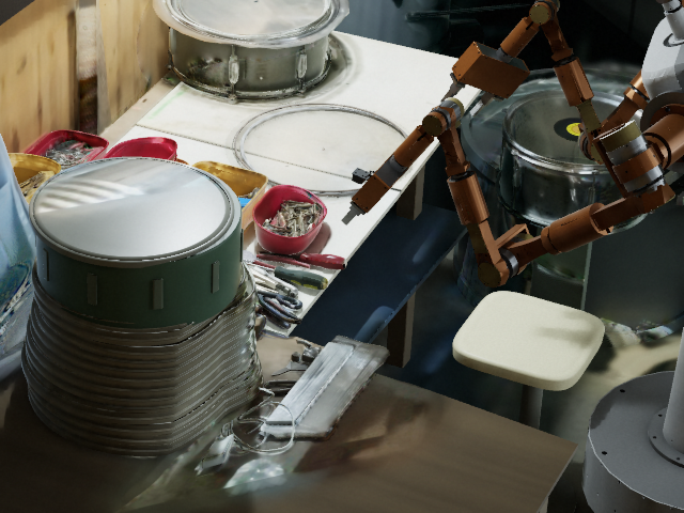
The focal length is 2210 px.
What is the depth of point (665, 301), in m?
5.88
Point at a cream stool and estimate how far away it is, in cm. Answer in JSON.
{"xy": [530, 327], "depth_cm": 509.5}
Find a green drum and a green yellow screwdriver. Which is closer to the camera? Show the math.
Green drum: pixel (93, 230), depth ≈ 394.2 cm
Green yellow screwdriver: pixel (311, 282), depth ≈ 451.6 cm
Compare the depths: 394.2 < 451.6
Closer: green drum
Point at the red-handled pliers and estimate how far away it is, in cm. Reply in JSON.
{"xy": [251, 258], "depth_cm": 460.9}
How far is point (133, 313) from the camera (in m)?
3.92
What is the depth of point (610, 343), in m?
5.87
